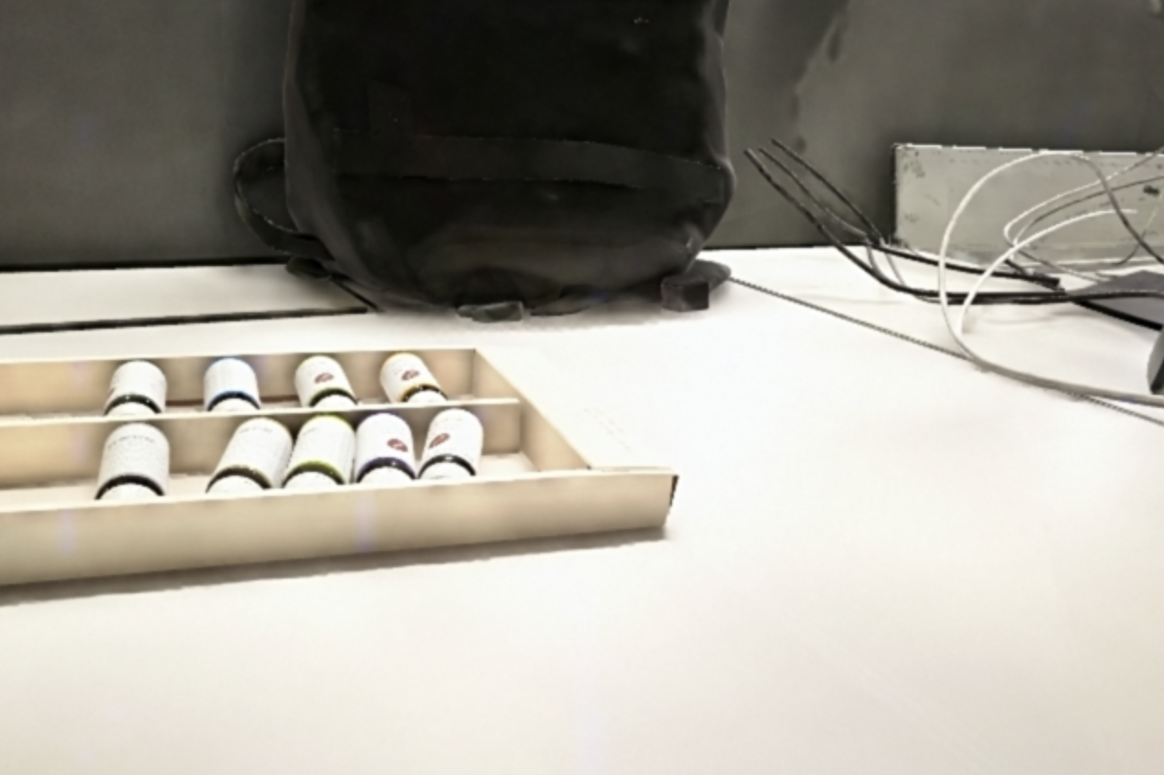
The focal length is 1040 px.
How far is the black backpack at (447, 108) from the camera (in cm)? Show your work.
Physical span: about 34.5 cm
Endpoints: (282, 108), (726, 108)
Span in pixels = 726 - 282 = 444 px
Depth = focal length * physical span / span in pixels = 1040 * 34.5 / 444 = 80.8 cm
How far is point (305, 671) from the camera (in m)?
0.30
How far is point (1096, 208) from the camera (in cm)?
136.6
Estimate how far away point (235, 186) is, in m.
0.78
